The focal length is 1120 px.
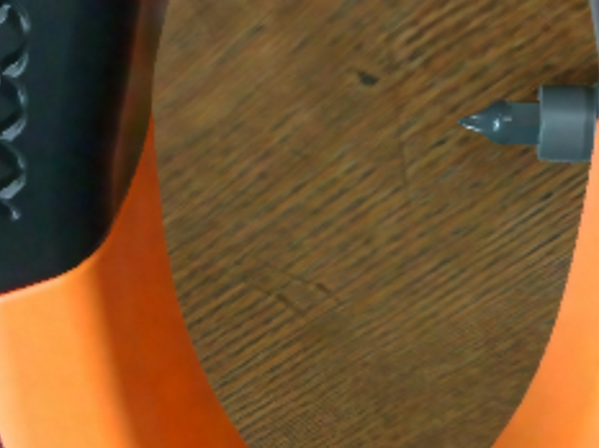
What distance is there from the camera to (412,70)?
0.569 ft

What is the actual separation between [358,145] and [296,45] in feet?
0.067

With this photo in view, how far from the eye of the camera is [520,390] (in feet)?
0.709

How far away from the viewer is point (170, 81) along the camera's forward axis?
0.586 ft

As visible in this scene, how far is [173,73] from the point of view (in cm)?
17.8

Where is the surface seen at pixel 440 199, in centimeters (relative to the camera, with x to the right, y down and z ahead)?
(2.4, -0.4, 18.8)

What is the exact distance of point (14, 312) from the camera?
64 mm

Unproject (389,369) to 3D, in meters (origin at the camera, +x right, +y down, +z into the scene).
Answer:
(0.017, 0.028, 0.215)

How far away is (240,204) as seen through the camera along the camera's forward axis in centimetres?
19.3

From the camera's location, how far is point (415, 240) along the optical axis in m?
0.195

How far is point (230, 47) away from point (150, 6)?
0.119 meters

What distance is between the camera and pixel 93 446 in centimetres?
7.2

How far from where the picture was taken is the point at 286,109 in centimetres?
18.0

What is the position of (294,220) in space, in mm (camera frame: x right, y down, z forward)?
(-1, -1, 194)
